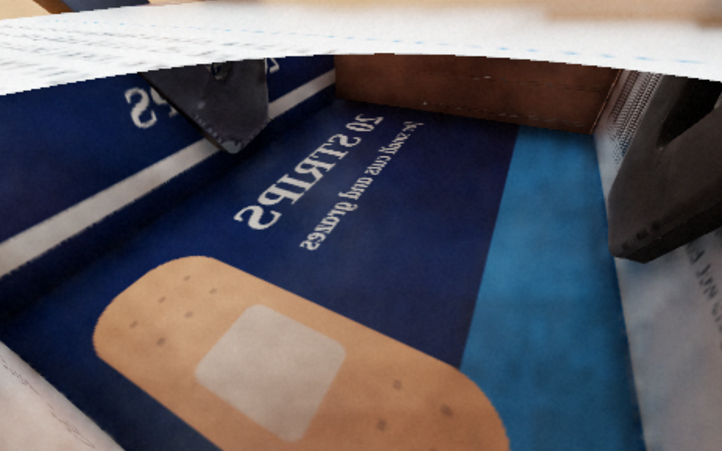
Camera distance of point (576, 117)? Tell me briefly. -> Estimated at 8.7 cm.
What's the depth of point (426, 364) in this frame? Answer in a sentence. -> It's about 4.3 cm away.
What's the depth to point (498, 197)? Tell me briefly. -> Looks like 7.0 cm.
